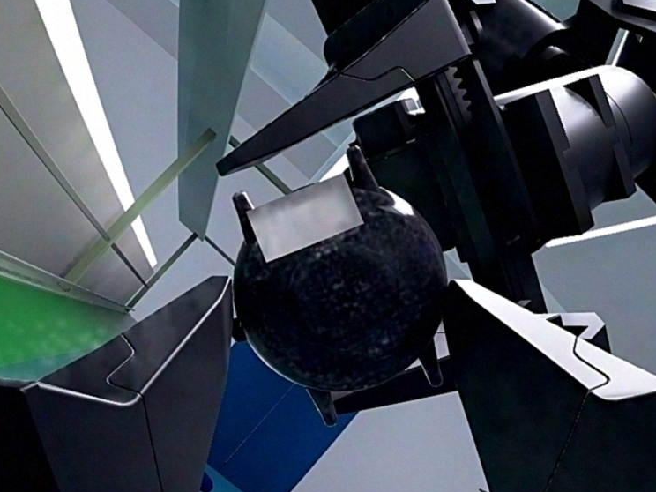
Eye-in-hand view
In this image, which is closer: the point at (614, 144) or the point at (293, 136)?
the point at (293, 136)
In this image, which is closer: the point at (356, 33) or the point at (120, 418)?
the point at (120, 418)
In this image, which is closer: the point at (550, 70) or the point at (248, 37)?
the point at (550, 70)
